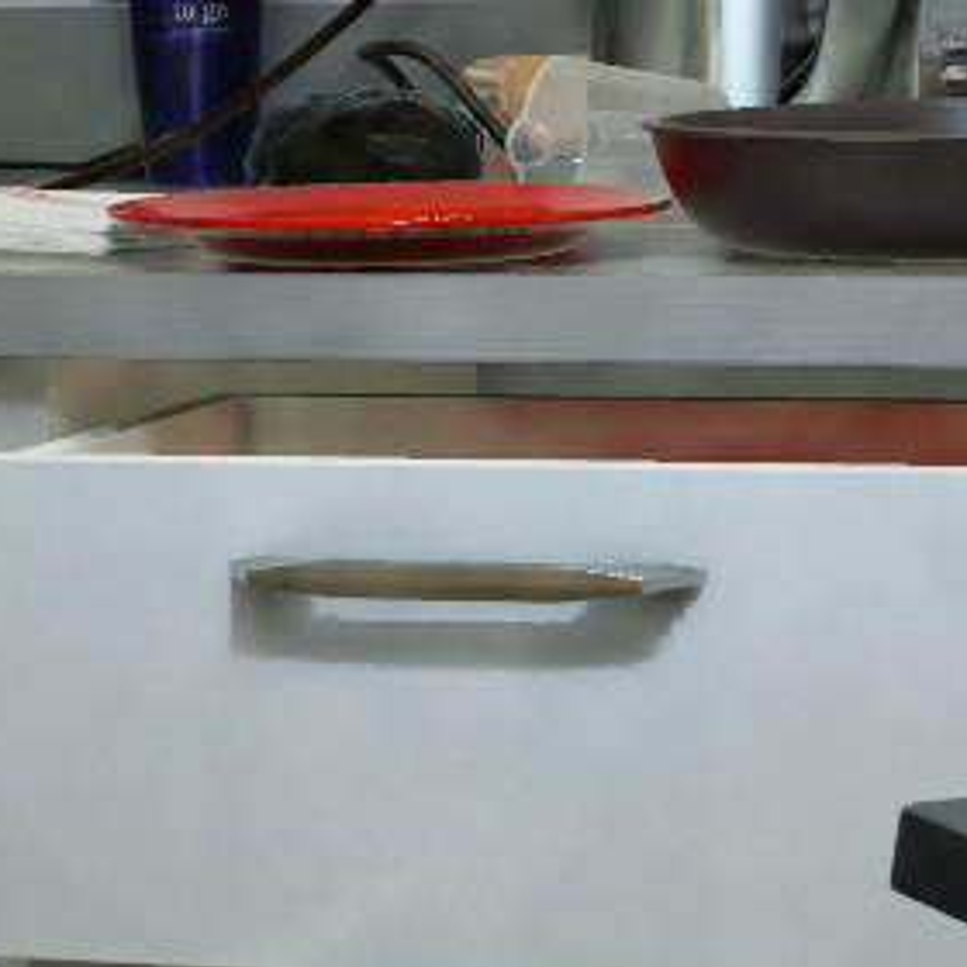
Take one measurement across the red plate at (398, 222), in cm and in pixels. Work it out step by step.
Real size ≈ 21.0 cm
Edge pixels: (124, 224), (600, 224)
Size in pixels = 600 − 124 = 476 px
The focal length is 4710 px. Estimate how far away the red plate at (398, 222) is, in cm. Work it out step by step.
Depth = focal length × real size / size in pixels = 4710 × 21.0 / 476 = 207.8 cm
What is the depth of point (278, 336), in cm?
206.3
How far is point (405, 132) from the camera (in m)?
2.463
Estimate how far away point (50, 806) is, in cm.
178.2
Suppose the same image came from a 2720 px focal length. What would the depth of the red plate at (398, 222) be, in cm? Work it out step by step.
Depth = focal length × real size / size in pixels = 2720 × 21.0 / 476 = 120.0 cm
